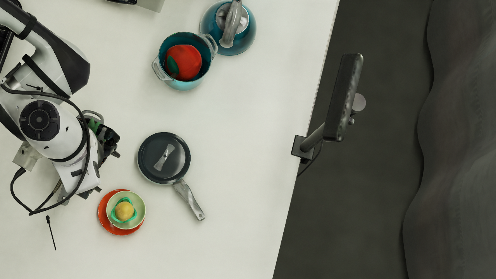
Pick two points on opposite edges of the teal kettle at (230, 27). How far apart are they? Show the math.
True size ≈ 12.5 cm
Endpoints: (211, 5), (248, 48)
Size in pixels = √((248 - 211)² + (48 - 5)²) = 57 px
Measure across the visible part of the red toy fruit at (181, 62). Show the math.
True size ≈ 8.0 cm
Endpoints: (164, 62), (201, 62)
Size in pixels = 201 - 164 = 37 px
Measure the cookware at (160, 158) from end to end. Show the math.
True size ≈ 11.3 cm
Endpoints: (137, 158), (191, 158)
Size in pixels = 191 - 137 = 54 px
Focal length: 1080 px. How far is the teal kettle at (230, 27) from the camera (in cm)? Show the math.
Distance = focal length × true size / size in pixels = 1080 × 12.5 / 57 = 236.8 cm
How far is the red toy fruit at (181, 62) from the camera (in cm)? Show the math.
Distance = focal length × true size / size in pixels = 1080 × 8.0 / 37 = 233.5 cm
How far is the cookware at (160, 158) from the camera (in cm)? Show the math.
Distance = focal length × true size / size in pixels = 1080 × 11.3 / 54 = 226.0 cm
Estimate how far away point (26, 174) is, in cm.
227.2
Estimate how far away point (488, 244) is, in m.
2.46
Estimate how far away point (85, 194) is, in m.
2.05
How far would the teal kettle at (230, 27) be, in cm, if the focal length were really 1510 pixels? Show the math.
Distance = focal length × true size / size in pixels = 1510 × 12.5 / 57 = 331.1 cm
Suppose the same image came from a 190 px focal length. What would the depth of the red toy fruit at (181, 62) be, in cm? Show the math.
Distance = focal length × true size / size in pixels = 190 × 8.0 / 37 = 41.1 cm
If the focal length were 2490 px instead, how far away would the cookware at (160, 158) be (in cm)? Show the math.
Distance = focal length × true size / size in pixels = 2490 × 11.3 / 54 = 521.1 cm
